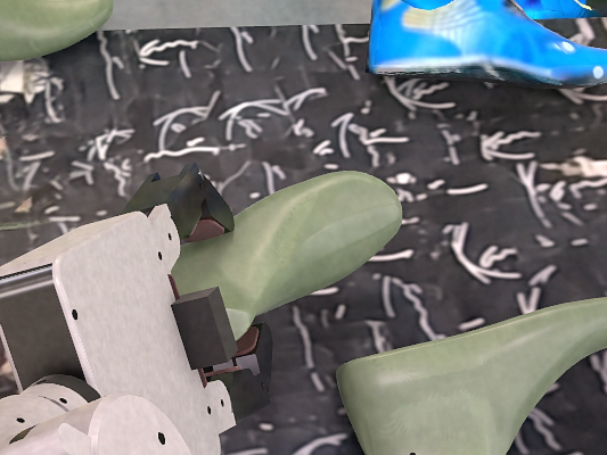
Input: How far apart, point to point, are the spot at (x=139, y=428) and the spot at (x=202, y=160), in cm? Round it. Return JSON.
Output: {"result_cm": 59}
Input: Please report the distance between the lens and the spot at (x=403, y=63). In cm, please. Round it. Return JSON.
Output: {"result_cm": 95}
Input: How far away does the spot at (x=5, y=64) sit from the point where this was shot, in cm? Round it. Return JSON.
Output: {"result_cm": 94}
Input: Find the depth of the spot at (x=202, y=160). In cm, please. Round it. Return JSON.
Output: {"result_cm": 91}
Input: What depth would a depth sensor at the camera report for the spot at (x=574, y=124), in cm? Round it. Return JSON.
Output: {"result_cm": 100}
